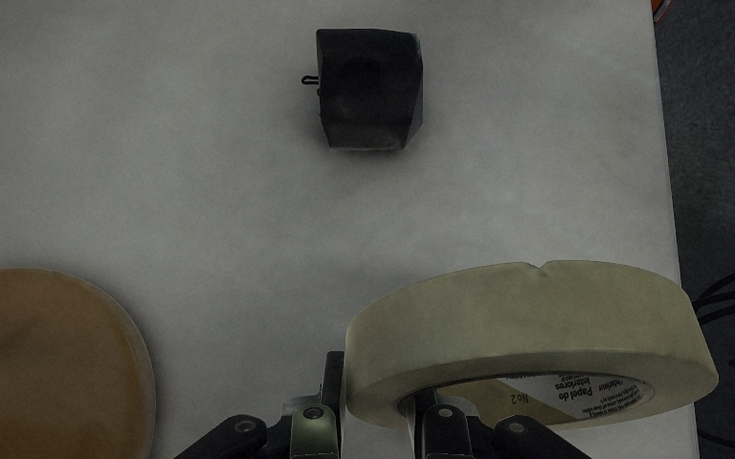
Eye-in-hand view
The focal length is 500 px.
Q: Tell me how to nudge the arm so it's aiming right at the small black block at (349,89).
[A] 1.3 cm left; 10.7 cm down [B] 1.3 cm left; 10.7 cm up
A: [B] 1.3 cm left; 10.7 cm up
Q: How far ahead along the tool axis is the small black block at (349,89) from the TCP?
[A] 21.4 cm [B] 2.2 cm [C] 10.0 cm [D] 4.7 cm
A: [C] 10.0 cm
